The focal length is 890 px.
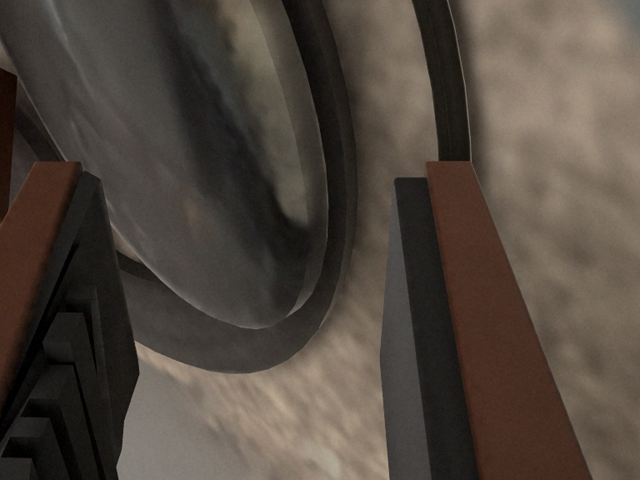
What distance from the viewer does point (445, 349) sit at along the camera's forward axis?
2.56 inches

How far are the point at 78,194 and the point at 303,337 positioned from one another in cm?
6.8

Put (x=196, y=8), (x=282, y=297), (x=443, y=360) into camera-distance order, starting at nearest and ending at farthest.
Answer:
(x=443, y=360), (x=196, y=8), (x=282, y=297)

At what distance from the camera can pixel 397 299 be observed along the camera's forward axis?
79 millimetres

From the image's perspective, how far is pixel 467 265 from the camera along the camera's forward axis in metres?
0.071

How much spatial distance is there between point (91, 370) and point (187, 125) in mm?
45

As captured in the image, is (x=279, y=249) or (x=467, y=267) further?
(x=279, y=249)

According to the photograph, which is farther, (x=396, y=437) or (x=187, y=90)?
(x=187, y=90)

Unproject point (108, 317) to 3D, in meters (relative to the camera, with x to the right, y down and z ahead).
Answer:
(-0.020, 0.007, 0.083)

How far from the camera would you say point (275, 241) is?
105 mm

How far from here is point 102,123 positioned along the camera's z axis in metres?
0.133

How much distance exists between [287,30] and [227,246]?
0.038 metres

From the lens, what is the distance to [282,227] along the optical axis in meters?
0.101

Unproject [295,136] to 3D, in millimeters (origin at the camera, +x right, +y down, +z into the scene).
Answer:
(-3, -11, 91)

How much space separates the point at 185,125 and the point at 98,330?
0.041 meters

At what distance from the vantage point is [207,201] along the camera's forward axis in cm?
11.5

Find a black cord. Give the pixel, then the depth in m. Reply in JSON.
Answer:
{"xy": [455, 94], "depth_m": 0.095}

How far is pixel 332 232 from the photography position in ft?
0.397
